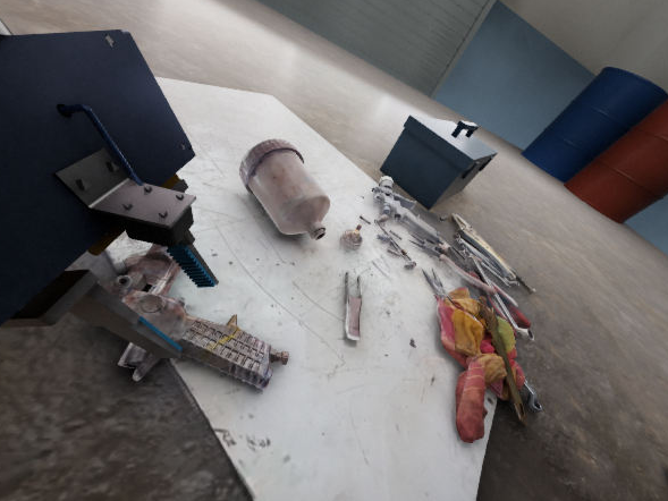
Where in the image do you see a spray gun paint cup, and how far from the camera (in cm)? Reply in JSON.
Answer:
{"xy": [297, 186], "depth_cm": 31.3}

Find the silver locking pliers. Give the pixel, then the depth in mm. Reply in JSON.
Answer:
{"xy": [457, 220], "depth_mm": 638}

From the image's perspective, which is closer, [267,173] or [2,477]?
[2,477]

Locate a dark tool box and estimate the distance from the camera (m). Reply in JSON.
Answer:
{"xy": [447, 159], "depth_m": 0.574}

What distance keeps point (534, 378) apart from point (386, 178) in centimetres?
45.8

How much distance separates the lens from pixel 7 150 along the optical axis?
0.090 meters

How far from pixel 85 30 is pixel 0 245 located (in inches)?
31.39

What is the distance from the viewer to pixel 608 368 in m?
0.482

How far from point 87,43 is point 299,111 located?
2.338ft

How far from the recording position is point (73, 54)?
113mm

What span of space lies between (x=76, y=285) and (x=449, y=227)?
667 millimetres

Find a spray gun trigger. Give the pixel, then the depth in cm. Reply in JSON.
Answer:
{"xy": [354, 314], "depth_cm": 30.5}

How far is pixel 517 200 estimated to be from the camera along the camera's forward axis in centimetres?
114.7

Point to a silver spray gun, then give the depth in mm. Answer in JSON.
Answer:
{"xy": [386, 196], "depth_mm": 530}

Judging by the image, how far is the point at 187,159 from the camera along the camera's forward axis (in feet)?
0.589

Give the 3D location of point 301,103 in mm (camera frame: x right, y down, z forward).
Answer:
(-107, -486, 806)

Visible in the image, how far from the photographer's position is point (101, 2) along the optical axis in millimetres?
690

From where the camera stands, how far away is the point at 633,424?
39.9 cm

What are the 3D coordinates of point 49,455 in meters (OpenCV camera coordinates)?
(-0.178, 0.128, 0.156)

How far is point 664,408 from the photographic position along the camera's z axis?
46.7cm

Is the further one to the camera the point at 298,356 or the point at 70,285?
the point at 298,356

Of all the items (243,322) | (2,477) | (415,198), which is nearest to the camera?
(2,477)
